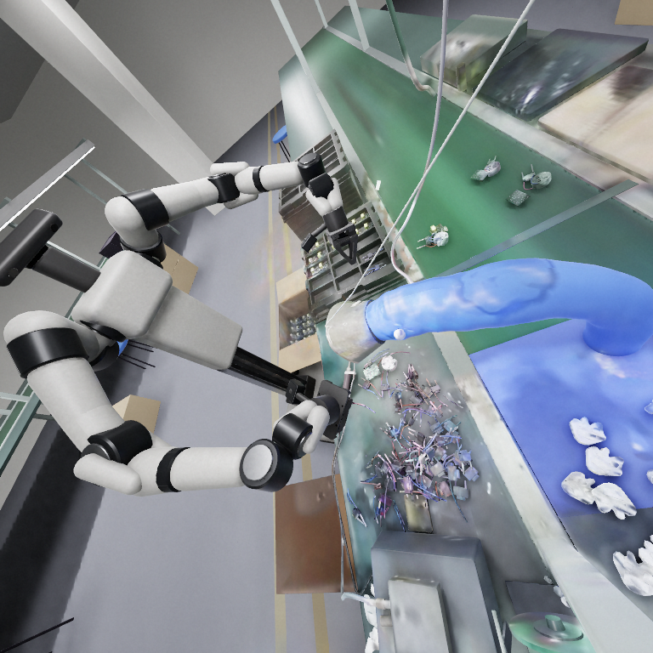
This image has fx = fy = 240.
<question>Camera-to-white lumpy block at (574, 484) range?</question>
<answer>38.2cm</answer>
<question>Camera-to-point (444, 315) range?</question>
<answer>39.4cm</answer>
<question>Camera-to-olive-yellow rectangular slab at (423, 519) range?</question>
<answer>46.8cm</answer>
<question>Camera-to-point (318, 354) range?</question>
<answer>138.2cm</answer>
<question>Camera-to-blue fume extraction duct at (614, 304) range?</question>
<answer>32.7cm</answer>
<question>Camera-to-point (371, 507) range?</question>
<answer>53.1cm</answer>
